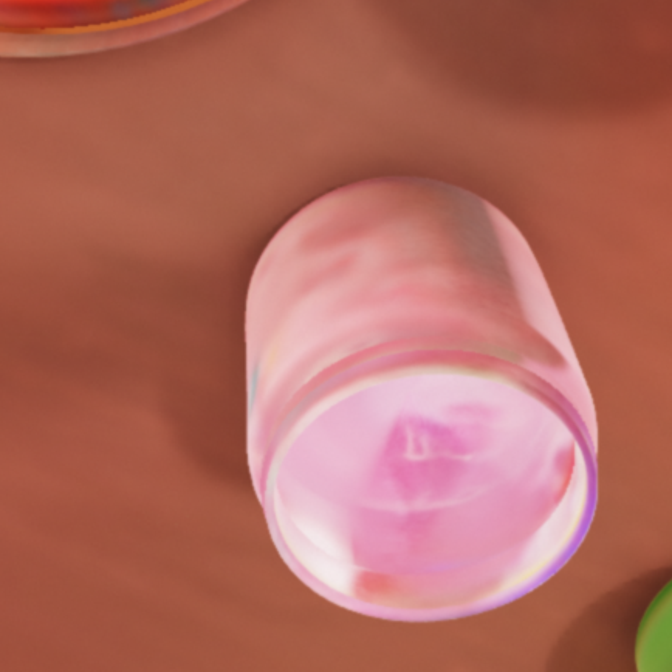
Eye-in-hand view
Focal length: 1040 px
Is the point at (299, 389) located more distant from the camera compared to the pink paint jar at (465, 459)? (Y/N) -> N
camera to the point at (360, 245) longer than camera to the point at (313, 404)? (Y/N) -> Y
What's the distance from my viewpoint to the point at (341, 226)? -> 28.4 centimetres from the camera.
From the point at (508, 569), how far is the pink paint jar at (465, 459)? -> I get 4.1 centimetres.
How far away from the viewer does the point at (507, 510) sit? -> The camera is 29.5 centimetres from the point at (507, 510).
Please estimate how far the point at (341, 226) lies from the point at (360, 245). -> About 1.5 centimetres.
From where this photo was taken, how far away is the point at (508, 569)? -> Approximately 27.1 centimetres.
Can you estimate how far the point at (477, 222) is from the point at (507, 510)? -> I get 8.1 centimetres.
